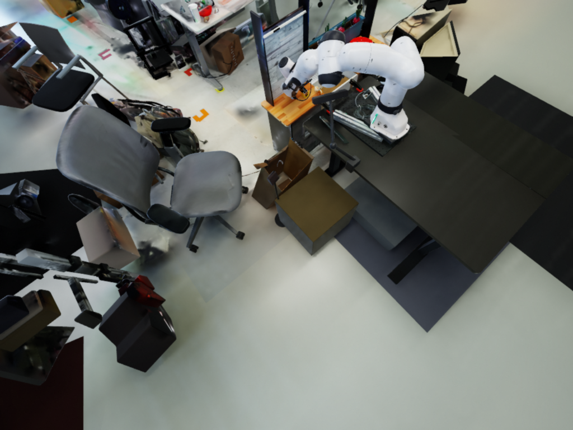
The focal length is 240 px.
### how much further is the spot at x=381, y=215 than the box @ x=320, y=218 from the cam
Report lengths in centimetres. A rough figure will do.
My estimate is 24 cm.

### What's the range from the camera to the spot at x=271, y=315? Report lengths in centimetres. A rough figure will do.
The spot at x=271, y=315 sits about 172 cm away.

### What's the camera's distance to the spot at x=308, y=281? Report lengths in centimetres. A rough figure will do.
Roughly 179 cm.

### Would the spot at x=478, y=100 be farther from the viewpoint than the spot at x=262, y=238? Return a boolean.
True

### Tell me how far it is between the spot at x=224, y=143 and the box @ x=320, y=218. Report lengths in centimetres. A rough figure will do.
About 136 cm.

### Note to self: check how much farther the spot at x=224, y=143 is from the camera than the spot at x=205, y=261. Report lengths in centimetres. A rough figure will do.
Estimated 43 cm.

